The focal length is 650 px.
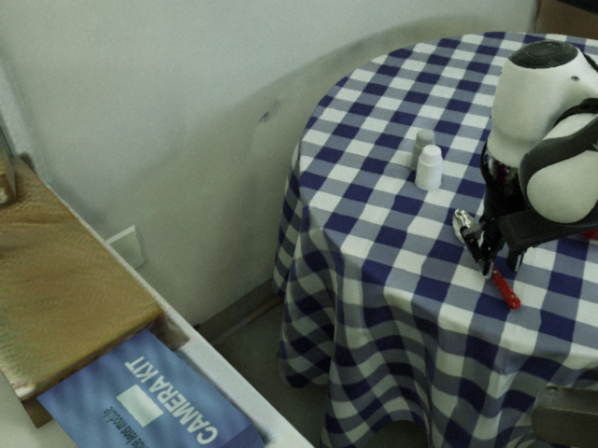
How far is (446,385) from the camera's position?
3.159 feet

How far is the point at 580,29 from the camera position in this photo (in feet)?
6.537

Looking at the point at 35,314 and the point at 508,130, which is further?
the point at 35,314

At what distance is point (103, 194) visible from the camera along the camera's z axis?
129.6cm

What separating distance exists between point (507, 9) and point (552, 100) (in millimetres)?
1432

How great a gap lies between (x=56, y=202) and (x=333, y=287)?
471 millimetres

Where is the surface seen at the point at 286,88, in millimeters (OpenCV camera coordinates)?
(-29, -313, 1496)

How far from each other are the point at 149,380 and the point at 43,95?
0.587m

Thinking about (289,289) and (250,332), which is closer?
(289,289)

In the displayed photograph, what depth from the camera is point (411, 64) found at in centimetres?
141.3

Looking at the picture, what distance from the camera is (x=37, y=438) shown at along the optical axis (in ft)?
2.575

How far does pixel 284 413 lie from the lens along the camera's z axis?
1.635 metres

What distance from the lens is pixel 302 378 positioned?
137.6 centimetres

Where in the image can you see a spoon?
(505, 287)

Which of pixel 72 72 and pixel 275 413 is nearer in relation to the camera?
pixel 275 413

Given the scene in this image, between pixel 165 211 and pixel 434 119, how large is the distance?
611 millimetres

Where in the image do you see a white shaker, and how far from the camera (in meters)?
(428,174), 1.079 meters

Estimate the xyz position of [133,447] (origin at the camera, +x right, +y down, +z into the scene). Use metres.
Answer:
(-0.179, 0.242, 0.702)

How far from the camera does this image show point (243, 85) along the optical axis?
1402 millimetres
